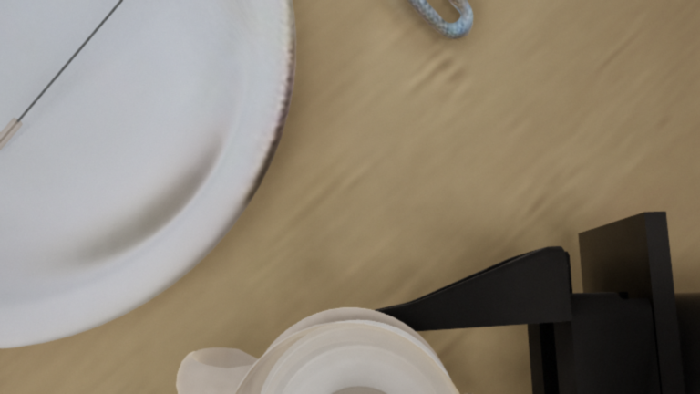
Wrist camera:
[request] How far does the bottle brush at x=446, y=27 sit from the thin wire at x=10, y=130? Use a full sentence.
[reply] The segment joining the thin wire at x=10, y=130 and the bottle brush at x=446, y=27 has a length of 18.0 cm.
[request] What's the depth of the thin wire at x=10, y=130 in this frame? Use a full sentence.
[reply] The estimated depth of the thin wire at x=10, y=130 from the camera is 24.8 cm.
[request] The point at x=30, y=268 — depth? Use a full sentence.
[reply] The camera's distance to the point at x=30, y=268 comes out to 23.3 cm.
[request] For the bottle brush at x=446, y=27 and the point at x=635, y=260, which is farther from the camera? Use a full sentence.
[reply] Comparing the bottle brush at x=446, y=27 with the point at x=635, y=260, the object at greater depth is the bottle brush at x=446, y=27.
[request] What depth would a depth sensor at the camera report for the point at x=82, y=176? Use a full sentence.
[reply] In camera coordinates, the point at x=82, y=176 has a depth of 25.6 cm.
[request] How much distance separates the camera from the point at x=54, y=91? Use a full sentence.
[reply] The point at x=54, y=91 appears at a camera distance of 26.1 cm.
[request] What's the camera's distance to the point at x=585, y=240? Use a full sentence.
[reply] Judging by eye, the point at x=585, y=240 is 22.8 cm from the camera.
